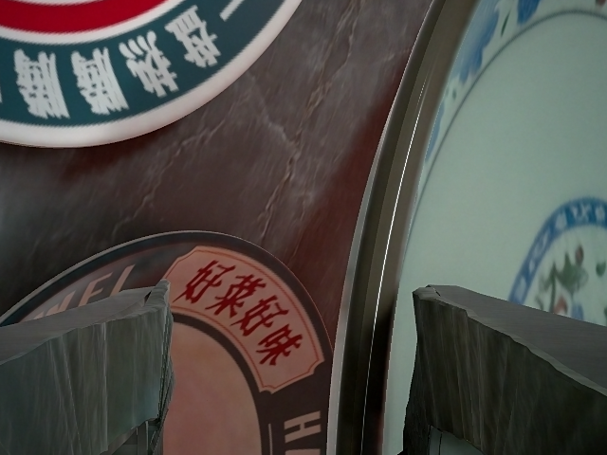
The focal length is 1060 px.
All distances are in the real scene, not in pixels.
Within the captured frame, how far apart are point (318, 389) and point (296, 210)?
5.2 cm

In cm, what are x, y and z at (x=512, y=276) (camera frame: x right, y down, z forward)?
(2.6, 0.6, 13.2)

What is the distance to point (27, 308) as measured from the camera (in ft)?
0.651

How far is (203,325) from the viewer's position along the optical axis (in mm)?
265

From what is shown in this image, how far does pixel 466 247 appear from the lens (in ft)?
0.404

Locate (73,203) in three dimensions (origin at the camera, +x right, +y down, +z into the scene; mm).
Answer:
(-50, -5, 230)

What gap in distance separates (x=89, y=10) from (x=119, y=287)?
0.059m

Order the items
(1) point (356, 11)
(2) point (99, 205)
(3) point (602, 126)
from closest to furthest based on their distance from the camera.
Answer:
1. (3) point (602, 126)
2. (2) point (99, 205)
3. (1) point (356, 11)

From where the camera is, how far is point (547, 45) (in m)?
0.137

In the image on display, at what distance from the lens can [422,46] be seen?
0.299 feet

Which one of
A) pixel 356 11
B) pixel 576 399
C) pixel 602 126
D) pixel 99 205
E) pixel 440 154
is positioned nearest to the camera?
pixel 576 399

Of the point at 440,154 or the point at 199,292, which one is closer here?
the point at 440,154

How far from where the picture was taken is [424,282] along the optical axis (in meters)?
0.116

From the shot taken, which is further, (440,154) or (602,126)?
(602,126)

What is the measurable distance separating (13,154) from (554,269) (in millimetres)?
119

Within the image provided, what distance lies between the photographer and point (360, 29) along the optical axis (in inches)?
12.32

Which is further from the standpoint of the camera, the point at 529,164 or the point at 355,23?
the point at 355,23

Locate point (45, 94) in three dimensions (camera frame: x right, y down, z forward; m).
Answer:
(-0.048, -0.025, 0.197)

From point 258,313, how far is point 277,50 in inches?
2.74

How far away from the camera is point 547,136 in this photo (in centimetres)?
13.9

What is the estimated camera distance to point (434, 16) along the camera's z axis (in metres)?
0.093

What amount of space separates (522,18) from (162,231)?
5.68 inches

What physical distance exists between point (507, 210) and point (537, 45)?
0.022 metres
